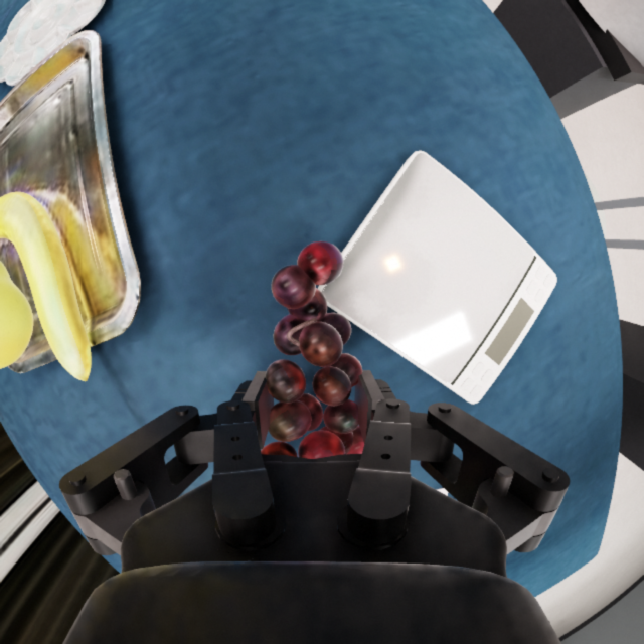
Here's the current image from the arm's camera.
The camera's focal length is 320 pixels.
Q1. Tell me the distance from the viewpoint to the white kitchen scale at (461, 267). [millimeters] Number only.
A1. 162

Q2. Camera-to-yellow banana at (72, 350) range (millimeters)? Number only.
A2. 150

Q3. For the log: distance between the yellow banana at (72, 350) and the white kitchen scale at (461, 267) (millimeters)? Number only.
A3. 235

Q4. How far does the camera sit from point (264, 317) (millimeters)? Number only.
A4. 186

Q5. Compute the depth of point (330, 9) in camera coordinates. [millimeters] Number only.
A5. 143

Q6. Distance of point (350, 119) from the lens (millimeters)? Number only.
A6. 162

